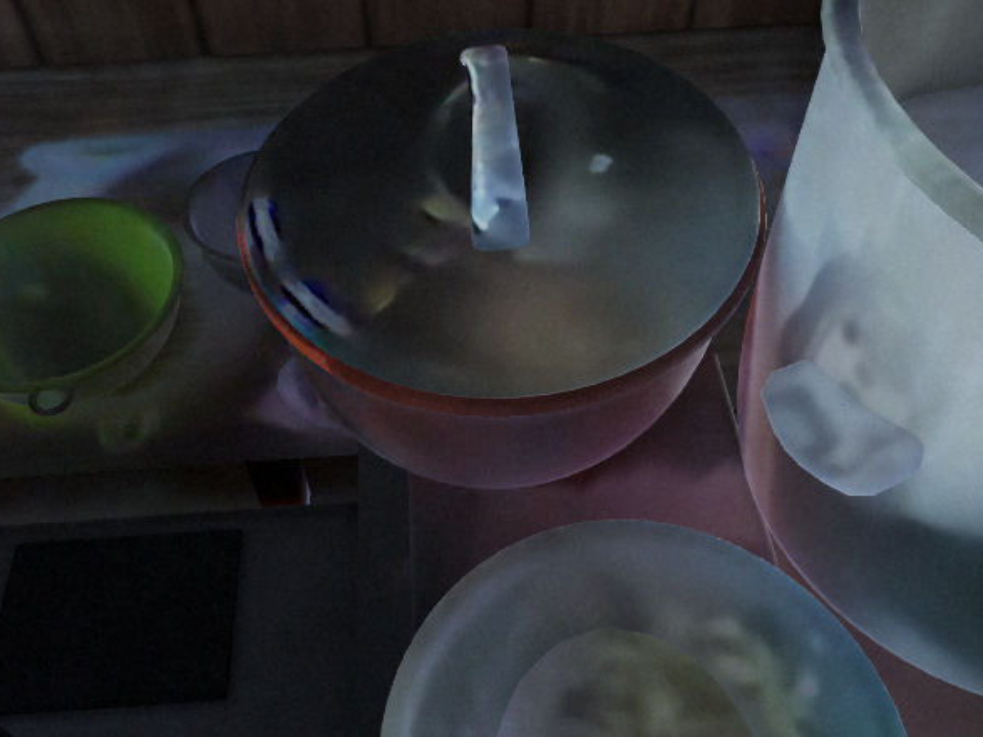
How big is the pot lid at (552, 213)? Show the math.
True size ≈ 27.0 cm
Edge pixels: (244, 213), (759, 213)
Size in pixels = 759 − 244 = 515 px
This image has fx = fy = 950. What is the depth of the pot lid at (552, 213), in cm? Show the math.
Depth = focal length × true size ÷ size in pixels = 950 × 27.0 ÷ 515 = 49.8 cm
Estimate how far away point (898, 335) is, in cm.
36.9
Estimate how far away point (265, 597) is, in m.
0.81
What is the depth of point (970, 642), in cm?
44.0
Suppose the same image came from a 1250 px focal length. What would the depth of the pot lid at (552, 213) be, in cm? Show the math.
Depth = focal length × true size ÷ size in pixels = 1250 × 27.0 ÷ 515 = 65.5 cm
